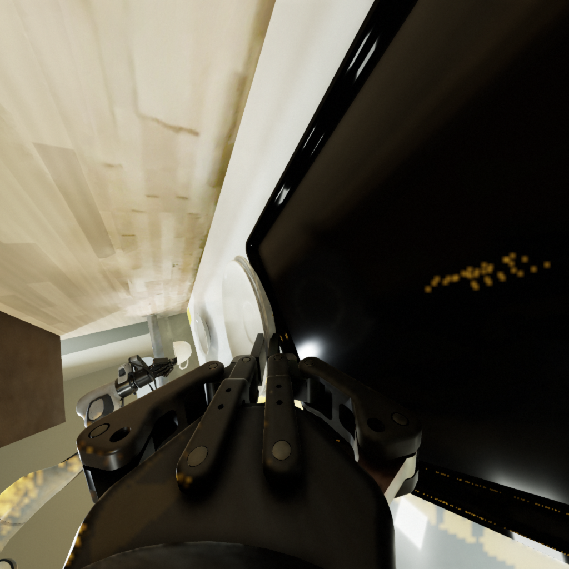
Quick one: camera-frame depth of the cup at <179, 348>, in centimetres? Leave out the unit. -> 84.4
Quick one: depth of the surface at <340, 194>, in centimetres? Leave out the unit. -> 16.3
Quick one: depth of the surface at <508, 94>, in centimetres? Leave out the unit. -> 8.6
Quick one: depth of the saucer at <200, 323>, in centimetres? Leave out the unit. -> 73.4
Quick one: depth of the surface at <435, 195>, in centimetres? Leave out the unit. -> 11.2
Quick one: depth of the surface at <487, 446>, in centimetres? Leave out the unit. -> 11.2
